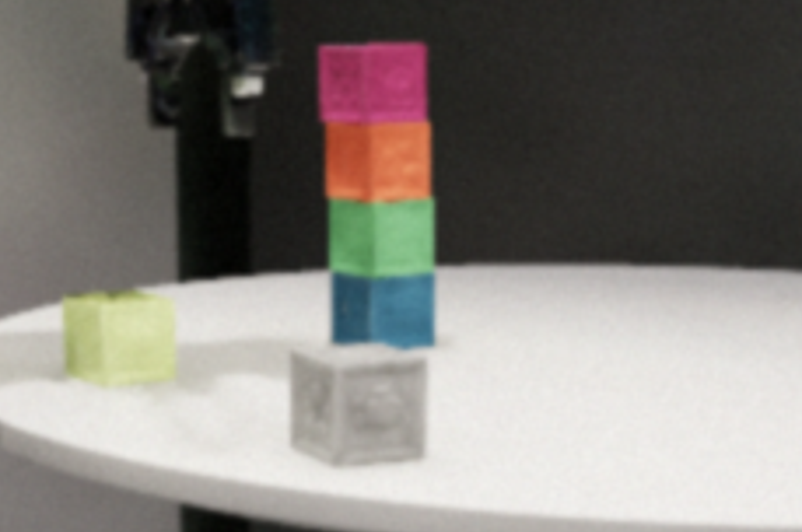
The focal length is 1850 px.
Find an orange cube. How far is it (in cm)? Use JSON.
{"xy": [404, 148], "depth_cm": 129.2}
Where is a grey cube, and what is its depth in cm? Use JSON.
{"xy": [365, 404], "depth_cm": 95.5}
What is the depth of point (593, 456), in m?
0.977
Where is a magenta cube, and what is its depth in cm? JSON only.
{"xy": [348, 78], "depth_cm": 128.4}
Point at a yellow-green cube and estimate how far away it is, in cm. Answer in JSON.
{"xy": [120, 337], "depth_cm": 118.2}
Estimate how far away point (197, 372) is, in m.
1.234
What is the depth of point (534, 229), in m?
2.219
